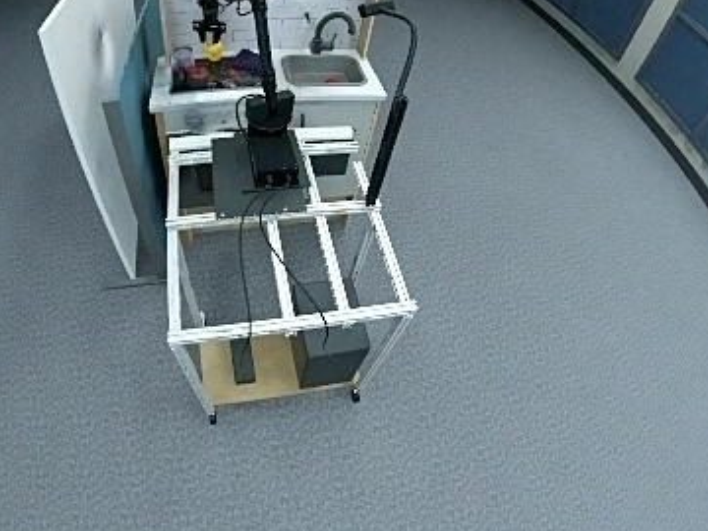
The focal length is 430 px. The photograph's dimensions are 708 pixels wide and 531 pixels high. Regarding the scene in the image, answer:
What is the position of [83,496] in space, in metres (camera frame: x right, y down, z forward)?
(-0.785, 0.681, 0.947)

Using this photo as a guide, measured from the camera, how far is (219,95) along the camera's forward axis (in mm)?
1027

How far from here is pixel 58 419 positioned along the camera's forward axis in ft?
3.44

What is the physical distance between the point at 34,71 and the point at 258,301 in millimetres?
2220

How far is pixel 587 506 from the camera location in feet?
3.92

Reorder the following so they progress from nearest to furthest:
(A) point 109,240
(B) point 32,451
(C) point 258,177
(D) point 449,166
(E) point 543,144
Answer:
(C) point 258,177 < (B) point 32,451 < (A) point 109,240 < (D) point 449,166 < (E) point 543,144

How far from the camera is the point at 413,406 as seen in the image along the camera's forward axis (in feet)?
4.32

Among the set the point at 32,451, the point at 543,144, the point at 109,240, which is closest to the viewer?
the point at 32,451

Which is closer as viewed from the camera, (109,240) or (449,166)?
(109,240)

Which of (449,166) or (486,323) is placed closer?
(486,323)

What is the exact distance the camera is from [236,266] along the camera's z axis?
148.0cm

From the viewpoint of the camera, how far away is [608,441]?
134.7 cm

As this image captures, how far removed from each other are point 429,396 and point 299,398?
42.3cm

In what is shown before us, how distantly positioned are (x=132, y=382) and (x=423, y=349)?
0.97 m

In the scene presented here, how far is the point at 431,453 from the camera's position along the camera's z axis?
1238 mm

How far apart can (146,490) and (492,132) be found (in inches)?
90.97

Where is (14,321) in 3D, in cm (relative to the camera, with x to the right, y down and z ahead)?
(-120.5, 19.8, 117.6)

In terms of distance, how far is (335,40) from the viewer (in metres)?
1.23

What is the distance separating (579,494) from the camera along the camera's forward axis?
1218mm

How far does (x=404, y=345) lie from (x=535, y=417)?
0.55 m

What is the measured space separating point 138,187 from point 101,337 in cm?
57.1

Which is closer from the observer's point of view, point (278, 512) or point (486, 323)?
point (278, 512)

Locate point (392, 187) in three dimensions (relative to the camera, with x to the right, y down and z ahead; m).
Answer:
(0.168, -0.337, 1.835)
